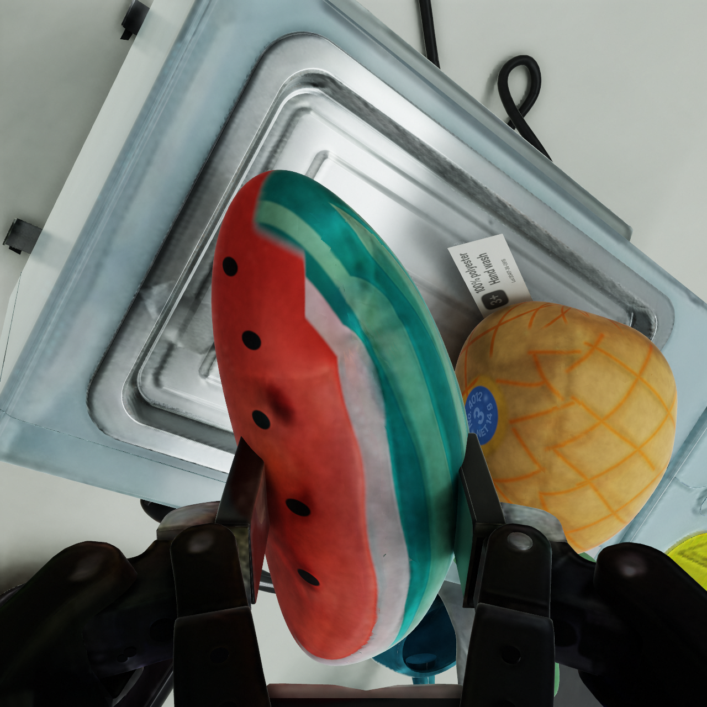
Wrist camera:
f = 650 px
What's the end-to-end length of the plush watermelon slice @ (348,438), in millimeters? 111
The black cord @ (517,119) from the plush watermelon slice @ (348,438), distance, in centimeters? 37
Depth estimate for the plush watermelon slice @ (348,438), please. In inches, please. 5
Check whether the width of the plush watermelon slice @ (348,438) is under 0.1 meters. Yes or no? Yes
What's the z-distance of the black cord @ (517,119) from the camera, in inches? 17
